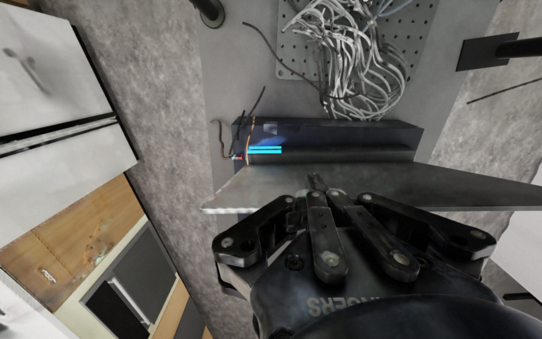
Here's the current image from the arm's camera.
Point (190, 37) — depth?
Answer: It's roughly 44.4 inches from the lens.
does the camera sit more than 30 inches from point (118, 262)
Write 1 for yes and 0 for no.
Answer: 1
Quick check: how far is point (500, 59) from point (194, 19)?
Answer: 51.4 inches or so.
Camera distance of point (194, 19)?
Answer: Maybe 42.9 inches.
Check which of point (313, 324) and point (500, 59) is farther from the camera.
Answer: It would be point (500, 59).
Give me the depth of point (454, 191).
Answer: Maybe 7.4 inches.
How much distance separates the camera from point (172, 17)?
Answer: It's about 42.8 inches away.
